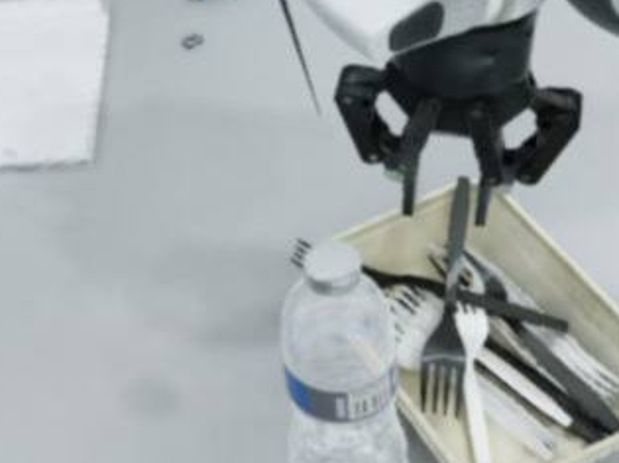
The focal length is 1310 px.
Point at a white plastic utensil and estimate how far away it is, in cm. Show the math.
Position in the image: (553, 411)
Endpoints: (479, 351), (569, 423)
Size in pixels = √((569 − 479)² + (423 − 351)²) = 115 px
Physical size ≈ 7.3 cm
Distance from the camera = focal length × physical size ÷ size in pixels = 1310 × 7.3 ÷ 115 = 83.2 cm
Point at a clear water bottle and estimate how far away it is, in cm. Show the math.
Position in the image: (335, 338)
Endpoints: (289, 398), (396, 389)
Size in pixels = √((396 − 289)² + (398 − 389)²) = 107 px
Physical size ≈ 5.9 cm
Distance from the camera = focal length × physical size ÷ size in pixels = 1310 × 5.9 ÷ 107 = 72.2 cm
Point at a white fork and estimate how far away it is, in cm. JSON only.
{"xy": [474, 340], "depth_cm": 83.3}
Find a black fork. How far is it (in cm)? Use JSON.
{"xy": [437, 346], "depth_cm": 82.9}
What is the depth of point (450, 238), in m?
0.865
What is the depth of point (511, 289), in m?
0.876
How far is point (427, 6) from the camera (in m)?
0.642
